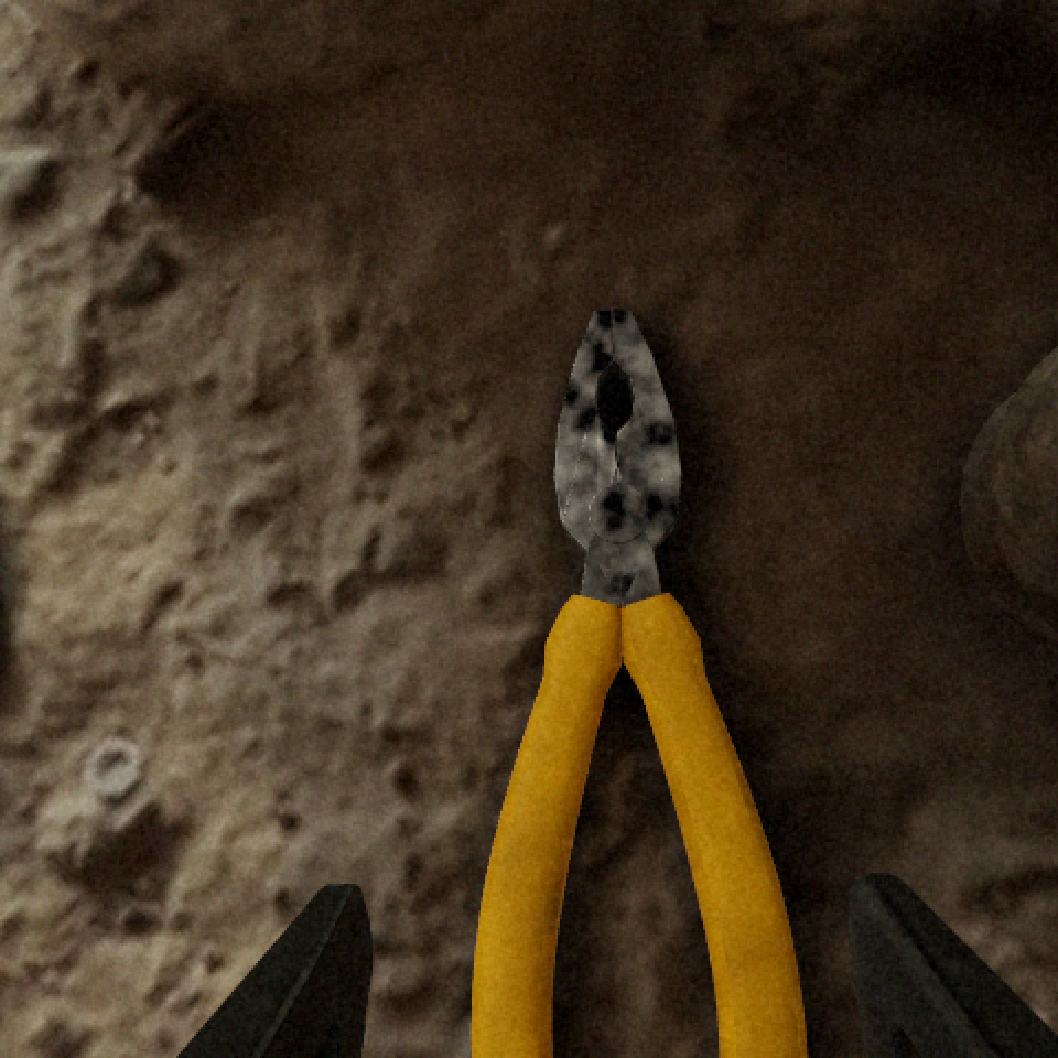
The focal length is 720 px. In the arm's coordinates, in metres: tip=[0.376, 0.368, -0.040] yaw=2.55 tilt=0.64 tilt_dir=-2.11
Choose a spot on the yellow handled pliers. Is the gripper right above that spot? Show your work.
Yellow handled pliers: at (642, 501)
Where the gripper would land: (603, 810)
Offset right in the picture ≈ 0.011 m
Offset up in the picture ≈ 0.064 m
Picture right, in the arm's axes = (cos(yaw), sin(yaw)) = (cos(2.55), sin(2.55)) = (-0.830, 0.558)
Picture up, in the arm's axes = (-sin(yaw), cos(yaw)) = (-0.558, -0.830)
Move = offset right × picture right + offset up × picture up = 0.011 × (-0.830, 0.558) + 0.064 × (-0.558, -0.830) = (-0.045, -0.047) m
Target = tip + move = (0.376, 0.368) + (-0.045, -0.047) = (0.331, 0.321) m
Distance to move = √((-0.045)² + (-0.047)²) = 0.065 m
Lined up (within 0.02 m)? 0.065 ≥ 0.02, so no
